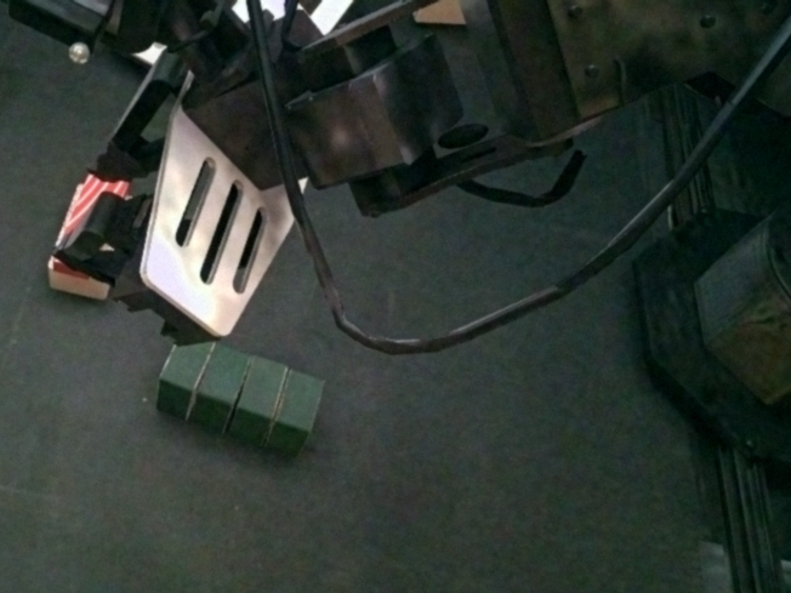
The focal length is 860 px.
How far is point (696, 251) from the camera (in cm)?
61.8
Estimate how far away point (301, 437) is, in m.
0.487
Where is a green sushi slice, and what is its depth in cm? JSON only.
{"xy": [226, 371], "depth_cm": 48.9}
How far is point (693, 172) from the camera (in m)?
0.221
